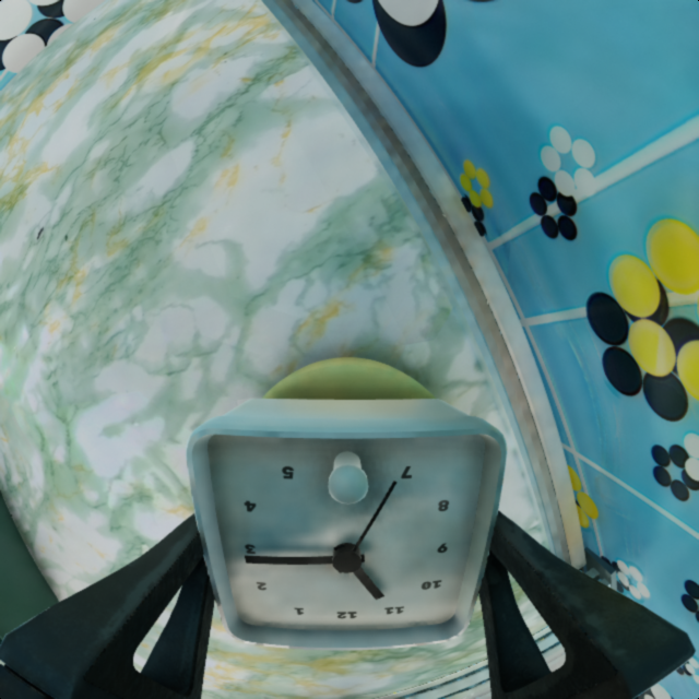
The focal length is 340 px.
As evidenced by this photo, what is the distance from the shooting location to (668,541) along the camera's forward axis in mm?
115

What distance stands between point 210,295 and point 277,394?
2.79 inches

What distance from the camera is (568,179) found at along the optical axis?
113 millimetres

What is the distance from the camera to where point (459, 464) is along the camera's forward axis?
83 mm

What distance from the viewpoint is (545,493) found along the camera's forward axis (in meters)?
0.22

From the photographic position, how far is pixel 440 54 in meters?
0.13

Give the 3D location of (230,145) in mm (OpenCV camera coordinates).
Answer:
(-65, -112, 156)

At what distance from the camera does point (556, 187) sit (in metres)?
0.12

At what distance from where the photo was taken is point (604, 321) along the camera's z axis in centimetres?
13.4

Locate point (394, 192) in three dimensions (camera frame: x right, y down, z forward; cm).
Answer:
(2.3, -8.0, 16.0)

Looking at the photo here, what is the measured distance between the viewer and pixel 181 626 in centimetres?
6.5

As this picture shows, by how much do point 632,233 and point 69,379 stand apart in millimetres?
301

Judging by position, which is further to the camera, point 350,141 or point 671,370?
point 350,141

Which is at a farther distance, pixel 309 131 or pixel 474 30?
pixel 309 131

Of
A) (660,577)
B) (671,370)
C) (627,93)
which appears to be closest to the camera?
(627,93)

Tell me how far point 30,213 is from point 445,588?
0.32 m

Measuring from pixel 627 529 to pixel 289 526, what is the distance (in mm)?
241
